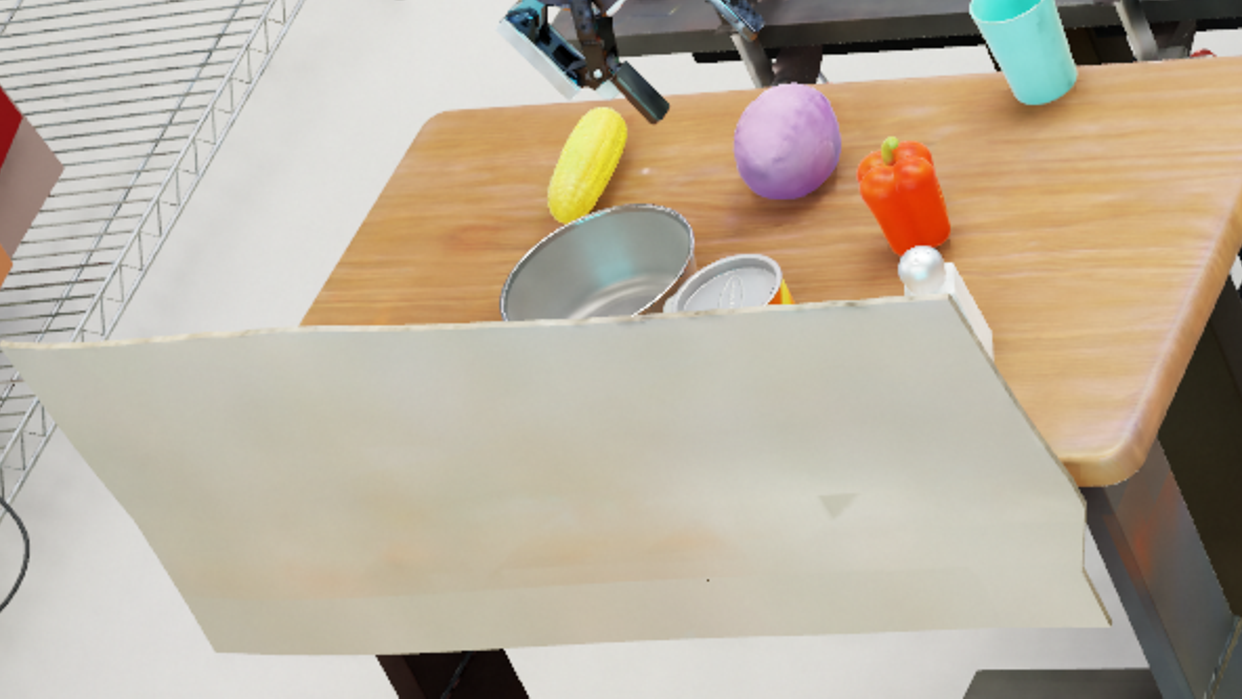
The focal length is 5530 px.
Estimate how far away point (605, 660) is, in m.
4.218
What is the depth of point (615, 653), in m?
4.220
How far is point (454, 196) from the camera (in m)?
3.357
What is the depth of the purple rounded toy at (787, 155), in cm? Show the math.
Physical span ≈ 6.7 cm
Edge pixels: (787, 84), (787, 198)
Apparent span = 198 − 84 = 114 px
Depth = focal length × physical span ÷ apparent span = 5530 × 6.7 ÷ 114 = 325.0 cm
